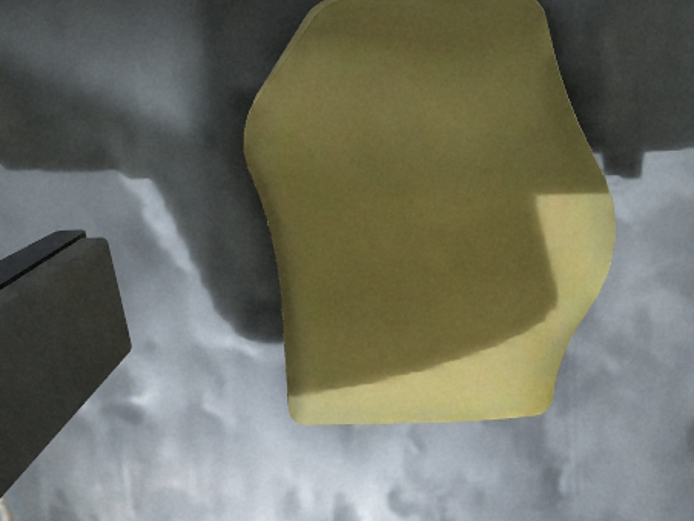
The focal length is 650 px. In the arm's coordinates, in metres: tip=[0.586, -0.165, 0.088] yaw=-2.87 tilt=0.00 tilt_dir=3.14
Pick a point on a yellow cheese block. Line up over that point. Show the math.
Yellow cheese block: pixel (392, 137)
Going straight down, the gripper lands at: (424, 212)
Offset right in the picture ≈ -0.006 m
Offset up in the picture ≈ 0.015 m
Picture right, in the arm's axes = (cos(yaw), sin(yaw)) = (cos(-2.87), sin(-2.87)) = (-0.963, -0.268)
Picture up, in the arm's axes = (-sin(yaw), cos(yaw)) = (0.268, -0.963)
Move = offset right * picture right + offset up * picture up = -0.006 * (-0.963, -0.268) + 0.015 * (0.268, -0.963) = (0.010, -0.013) m
New position = tip + move = (0.586, -0.165) + (0.010, -0.013) = (0.596, -0.178) m
Length of the move = sqrt(0.010^2 + (-0.013)^2) = 0.016 m
Lined up before the move (within 0.02 m)? 0.016 < 0.02, so yes
